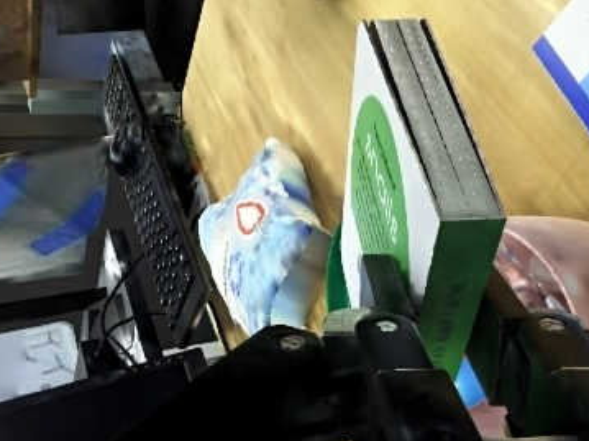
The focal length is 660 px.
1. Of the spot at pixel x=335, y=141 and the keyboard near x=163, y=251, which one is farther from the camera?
the keyboard near x=163, y=251
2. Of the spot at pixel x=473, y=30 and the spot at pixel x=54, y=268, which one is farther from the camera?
the spot at pixel x=54, y=268
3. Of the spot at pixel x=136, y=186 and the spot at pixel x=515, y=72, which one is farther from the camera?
the spot at pixel x=136, y=186
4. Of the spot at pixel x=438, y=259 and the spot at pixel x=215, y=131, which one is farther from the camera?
the spot at pixel x=215, y=131
